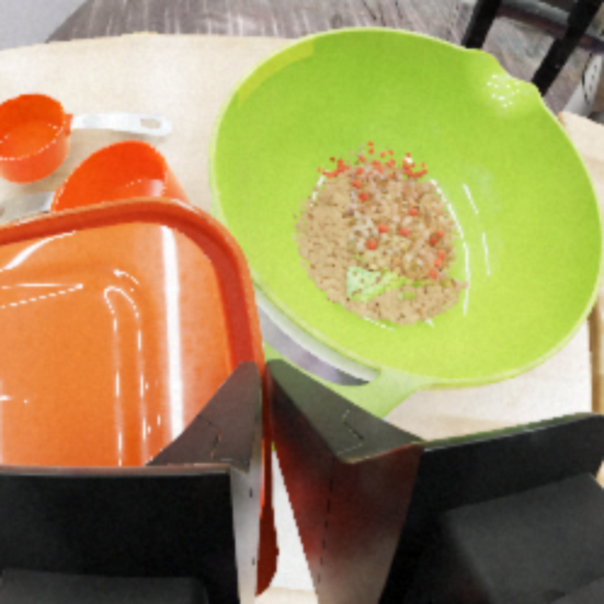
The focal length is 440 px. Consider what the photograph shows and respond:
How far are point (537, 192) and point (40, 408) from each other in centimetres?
25.6

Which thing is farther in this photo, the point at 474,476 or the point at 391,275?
the point at 391,275

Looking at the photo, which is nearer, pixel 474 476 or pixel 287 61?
pixel 474 476

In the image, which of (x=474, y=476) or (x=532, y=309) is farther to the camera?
(x=532, y=309)

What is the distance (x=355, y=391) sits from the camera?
0.143 meters

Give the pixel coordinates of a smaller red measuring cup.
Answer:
[23,144]

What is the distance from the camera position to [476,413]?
0.233 meters

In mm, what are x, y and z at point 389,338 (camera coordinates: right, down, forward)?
(46, 19, 228)

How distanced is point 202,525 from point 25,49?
44.9cm

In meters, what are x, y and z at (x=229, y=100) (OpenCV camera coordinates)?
(-0.030, -0.089, 0.177)

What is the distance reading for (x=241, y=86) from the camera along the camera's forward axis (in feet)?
0.595

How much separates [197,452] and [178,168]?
0.244 m

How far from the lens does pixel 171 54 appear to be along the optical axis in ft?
1.001

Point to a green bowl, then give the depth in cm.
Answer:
(539, 192), 22.1 cm

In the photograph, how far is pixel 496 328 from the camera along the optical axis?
215 mm

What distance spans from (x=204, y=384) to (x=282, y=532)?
137mm

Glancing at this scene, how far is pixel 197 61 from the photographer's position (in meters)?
0.303

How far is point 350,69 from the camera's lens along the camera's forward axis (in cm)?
22.6

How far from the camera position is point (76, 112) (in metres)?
0.281
